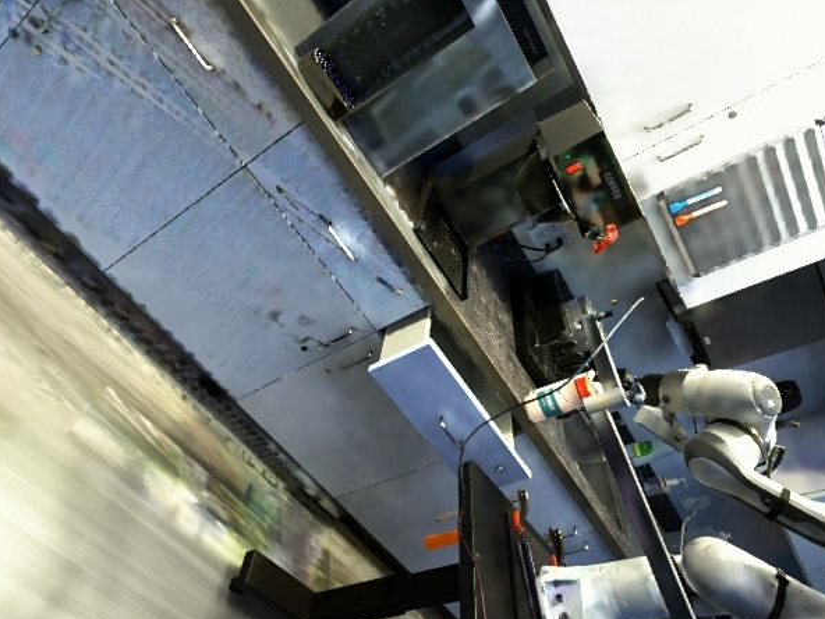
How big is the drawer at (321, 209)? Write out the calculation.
Actual span ≈ 49.7 cm
Edges: (274, 143), (399, 319)
Apparent span = √((399 - 274)² + (319 - 143)²) = 216 px
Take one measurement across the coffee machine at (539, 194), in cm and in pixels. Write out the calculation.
Actual span ≈ 44.6 cm
Edges: (430, 256), (615, 151)
Apparent span = √((615 - 430)² + (256 - 151)²) = 213 px
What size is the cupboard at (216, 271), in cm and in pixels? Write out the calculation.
Actual span ≈ 49.7 cm
Edges: (174, 218), (294, 370)
Apparent span = √((294 - 174)² + (370 - 218)²) = 194 px
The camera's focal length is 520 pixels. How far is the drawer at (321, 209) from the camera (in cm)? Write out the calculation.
Depth = focal length · actual span / apparent span = 520 · 49.7 / 216 = 119.6 cm
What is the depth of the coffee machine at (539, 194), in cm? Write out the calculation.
Depth = focal length · actual span / apparent span = 520 · 44.6 / 213 = 108.9 cm
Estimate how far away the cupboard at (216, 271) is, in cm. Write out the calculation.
Depth = focal length · actual span / apparent span = 520 · 49.7 / 194 = 133.2 cm
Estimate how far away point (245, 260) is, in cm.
124.2
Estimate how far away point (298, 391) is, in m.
1.460
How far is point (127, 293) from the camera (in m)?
1.347
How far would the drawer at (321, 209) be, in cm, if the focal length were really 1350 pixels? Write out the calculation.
Depth = focal length · actual span / apparent span = 1350 · 49.7 / 216 = 310.6 cm
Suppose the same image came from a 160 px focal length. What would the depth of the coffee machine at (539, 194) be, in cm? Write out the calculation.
Depth = focal length · actual span / apparent span = 160 · 44.6 / 213 = 33.5 cm
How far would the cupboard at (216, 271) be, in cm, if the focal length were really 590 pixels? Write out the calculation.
Depth = focal length · actual span / apparent span = 590 · 49.7 / 194 = 151.1 cm
